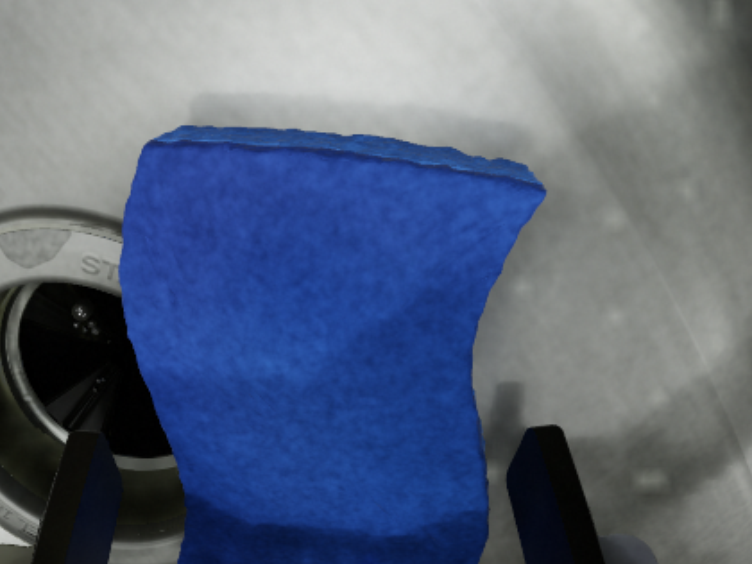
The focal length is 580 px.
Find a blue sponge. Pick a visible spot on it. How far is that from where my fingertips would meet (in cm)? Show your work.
Where the fingertips would meet: pixel (316, 414), depth ≈ 12.3 cm
Blue sponge: pixel (344, 477), depth ≈ 11.1 cm
Ahead = object depth - fingertip depth = 11.1 - 12.3 = -1.2 cm
Right of the fingertips ≈ 0.6 cm
Down from the fingertips ≈ 1.0 cm
Distance = √(ahead² + right² + down²) = √((-1.2)² + 0.6² + 1.0²) = 1.7 cm
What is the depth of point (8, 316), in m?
0.176
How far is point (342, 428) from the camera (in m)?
0.107
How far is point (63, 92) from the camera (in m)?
0.118
